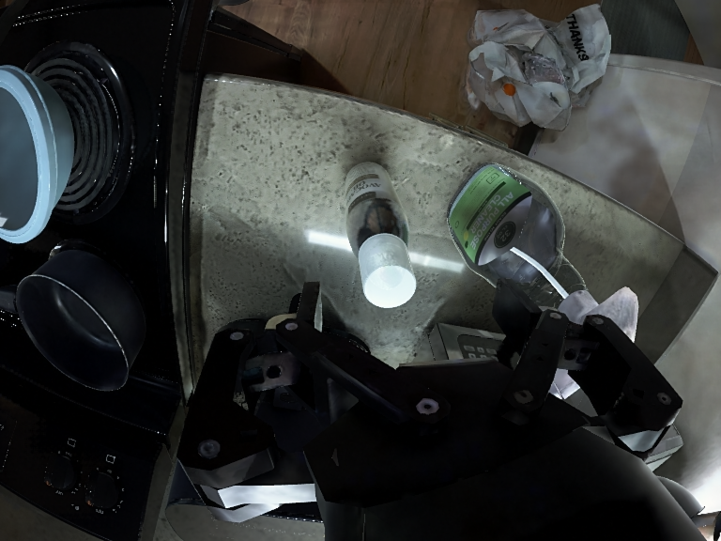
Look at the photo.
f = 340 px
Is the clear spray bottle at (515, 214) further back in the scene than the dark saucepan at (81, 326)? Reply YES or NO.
NO
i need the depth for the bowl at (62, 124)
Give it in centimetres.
20.9 centimetres
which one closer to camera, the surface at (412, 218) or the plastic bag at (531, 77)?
the surface at (412, 218)
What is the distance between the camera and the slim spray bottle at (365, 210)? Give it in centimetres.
25.8 centimetres
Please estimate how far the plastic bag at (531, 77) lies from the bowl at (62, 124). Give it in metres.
0.985 metres
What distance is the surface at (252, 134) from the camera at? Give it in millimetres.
348 millimetres
